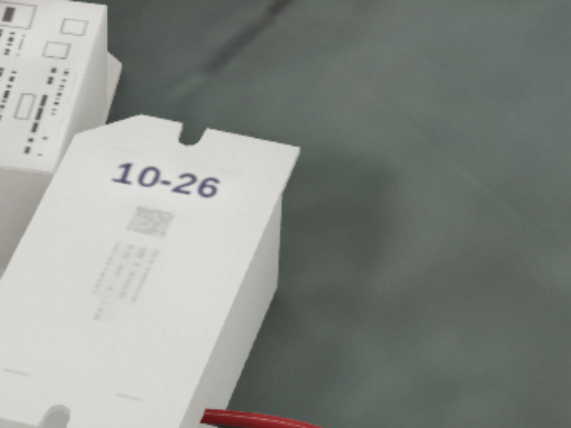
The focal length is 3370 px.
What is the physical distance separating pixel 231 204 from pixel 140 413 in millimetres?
59

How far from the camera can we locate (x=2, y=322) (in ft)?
2.003

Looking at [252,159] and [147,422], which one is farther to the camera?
[252,159]

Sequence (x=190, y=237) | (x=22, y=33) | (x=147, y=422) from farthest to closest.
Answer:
(x=22, y=33) > (x=190, y=237) > (x=147, y=422)

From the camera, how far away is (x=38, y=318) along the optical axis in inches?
24.09

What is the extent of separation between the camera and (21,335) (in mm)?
608

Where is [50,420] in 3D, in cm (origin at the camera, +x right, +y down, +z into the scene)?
(-4.2, 3.7, 60.4)

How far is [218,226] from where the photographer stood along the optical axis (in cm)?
63.3

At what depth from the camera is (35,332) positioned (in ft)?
1.998

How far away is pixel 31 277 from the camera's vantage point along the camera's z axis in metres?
0.620

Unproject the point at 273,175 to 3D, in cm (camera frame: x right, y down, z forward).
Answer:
(-0.2, -0.7, 64.5)

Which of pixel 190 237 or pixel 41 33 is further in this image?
pixel 41 33

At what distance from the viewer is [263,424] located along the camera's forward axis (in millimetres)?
614

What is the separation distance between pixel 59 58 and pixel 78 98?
0.041 ft

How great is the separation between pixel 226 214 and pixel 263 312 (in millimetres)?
26

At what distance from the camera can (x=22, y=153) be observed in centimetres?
64.7

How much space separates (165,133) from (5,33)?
4.4cm

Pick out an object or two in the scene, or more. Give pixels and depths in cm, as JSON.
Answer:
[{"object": "driver", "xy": [161, 338], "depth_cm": 60.9}]
